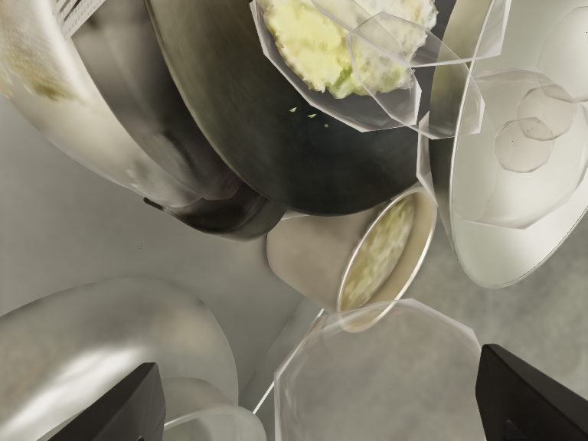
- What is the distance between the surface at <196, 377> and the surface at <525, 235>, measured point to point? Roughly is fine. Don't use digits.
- Thirty-two centimetres.
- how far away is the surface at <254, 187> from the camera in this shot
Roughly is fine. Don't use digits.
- Twenty-eight centimetres.
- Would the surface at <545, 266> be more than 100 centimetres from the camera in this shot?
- No.
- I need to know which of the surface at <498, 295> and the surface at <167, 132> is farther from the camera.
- The surface at <498, 295>.
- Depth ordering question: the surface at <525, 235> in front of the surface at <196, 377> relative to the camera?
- Yes.
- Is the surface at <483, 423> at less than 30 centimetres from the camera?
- Yes.
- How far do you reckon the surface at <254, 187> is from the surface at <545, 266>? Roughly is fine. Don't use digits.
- Fifty-two centimetres.
